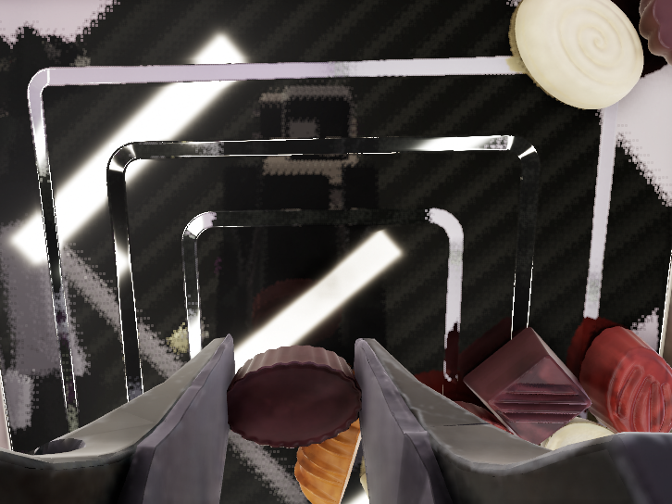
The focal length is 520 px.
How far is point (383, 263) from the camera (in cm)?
16.6
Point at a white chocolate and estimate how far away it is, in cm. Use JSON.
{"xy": [599, 36], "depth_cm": 13.9}
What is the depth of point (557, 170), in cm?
15.9
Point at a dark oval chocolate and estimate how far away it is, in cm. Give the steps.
Location: (314, 384)
Endpoints: (226, 396), (361, 396)
Apparent size = 361 − 226 = 135 px
Actual size ≈ 3.5 cm
Distance from the camera = focal length × actual size ÷ apparent size = 520 × 3.5 ÷ 135 = 13.5 cm
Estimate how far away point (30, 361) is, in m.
0.177
